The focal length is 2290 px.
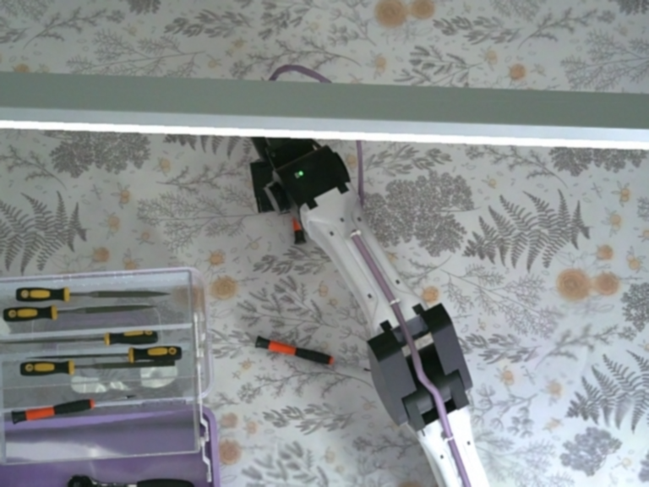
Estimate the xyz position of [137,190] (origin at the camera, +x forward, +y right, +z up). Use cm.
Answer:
(277.0, -22.7, 6.4)

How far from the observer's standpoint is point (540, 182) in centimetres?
280.0

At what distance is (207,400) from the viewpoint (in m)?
2.712

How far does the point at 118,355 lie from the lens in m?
2.598

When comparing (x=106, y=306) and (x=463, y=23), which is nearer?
(x=106, y=306)

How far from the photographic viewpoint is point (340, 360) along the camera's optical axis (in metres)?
2.733

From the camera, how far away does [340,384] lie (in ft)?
8.942

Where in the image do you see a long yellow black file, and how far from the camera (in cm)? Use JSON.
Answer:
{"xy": [54, 295], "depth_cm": 260.9}

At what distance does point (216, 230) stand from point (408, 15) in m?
0.365

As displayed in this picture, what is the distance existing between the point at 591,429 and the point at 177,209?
56.5 cm

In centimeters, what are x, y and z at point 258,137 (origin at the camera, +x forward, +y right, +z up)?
(253.9, -7.4, 11.8)

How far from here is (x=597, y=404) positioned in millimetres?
2736

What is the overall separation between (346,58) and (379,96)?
1.053 meters

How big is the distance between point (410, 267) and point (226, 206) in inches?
9.22

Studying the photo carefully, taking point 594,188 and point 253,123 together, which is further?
point 594,188

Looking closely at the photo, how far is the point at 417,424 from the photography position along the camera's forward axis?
2414 millimetres

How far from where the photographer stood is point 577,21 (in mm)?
2853
